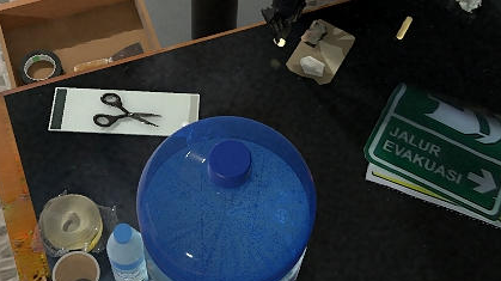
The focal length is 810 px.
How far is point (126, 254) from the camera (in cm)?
130.3
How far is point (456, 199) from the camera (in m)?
1.59
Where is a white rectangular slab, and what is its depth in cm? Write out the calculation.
Location: (67, 112)
Opposite edges: (51, 108), (198, 116)
Span in the image = √((198 − 51)² + (116 − 108)²) = 147 px
Actual span ≈ 29.7 cm
Depth = focal length × actual span ÷ span in the image = 810 × 29.7 ÷ 147 = 163.7 cm
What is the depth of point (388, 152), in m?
1.64
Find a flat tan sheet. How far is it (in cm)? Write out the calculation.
Location: (333, 42)
Opposite edges: (301, 40), (340, 64)
Span in the image = √((340 − 301)² + (64 − 40)²) = 46 px
Actual span ≈ 10.0 cm
Depth = focal length × actual span ÷ span in the image = 810 × 10.0 ÷ 46 = 176.1 cm
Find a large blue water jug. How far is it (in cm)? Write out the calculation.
Location: (245, 177)
Opposite edges: (136, 199), (303, 255)
Span in the image = √((303 − 136)² + (255 − 199)²) = 176 px
Actual span ≈ 25.1 cm
Depth = focal length × actual span ÷ span in the image = 810 × 25.1 ÷ 176 = 115.5 cm
